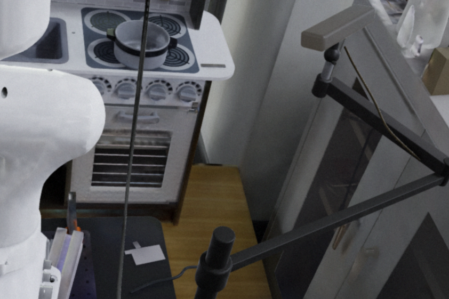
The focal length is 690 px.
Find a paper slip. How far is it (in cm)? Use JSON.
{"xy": [152, 255], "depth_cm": 123.5}
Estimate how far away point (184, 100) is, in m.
1.624
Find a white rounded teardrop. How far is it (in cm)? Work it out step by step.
Position in the image: (409, 22)
Endpoints: (400, 46), (413, 7)
Apparent size = √((413 - 400)² + (46 - 7)²) = 41 px
Physical size ≈ 8.4 cm
Distance = focal length × physical size / apparent size = 690 × 8.4 / 41 = 141.4 cm
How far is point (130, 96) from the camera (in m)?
1.573
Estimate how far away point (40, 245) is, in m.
1.004
